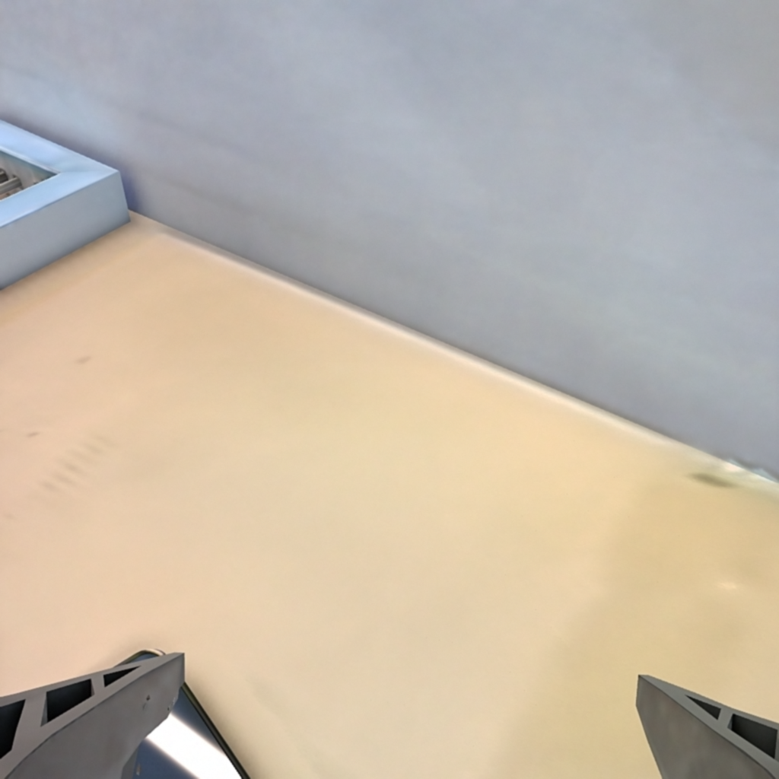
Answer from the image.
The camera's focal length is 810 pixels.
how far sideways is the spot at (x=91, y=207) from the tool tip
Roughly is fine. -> Roughly 0.20 m left.
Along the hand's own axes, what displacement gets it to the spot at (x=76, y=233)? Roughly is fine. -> 0.21 m left, 0.08 m up and 0.37 m forward in the hand's frame.
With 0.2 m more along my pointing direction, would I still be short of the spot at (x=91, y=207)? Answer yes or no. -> Yes
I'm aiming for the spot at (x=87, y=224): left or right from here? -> Looks like left.
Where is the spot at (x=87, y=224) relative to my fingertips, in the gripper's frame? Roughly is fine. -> Measured from the fingertips in the end effector's frame, the spot at (x=87, y=224) lies 0.20 m left, 0.09 m up and 0.38 m forward.
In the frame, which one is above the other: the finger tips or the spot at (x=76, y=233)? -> The spot at (x=76, y=233) appears above the finger tips in the frame.
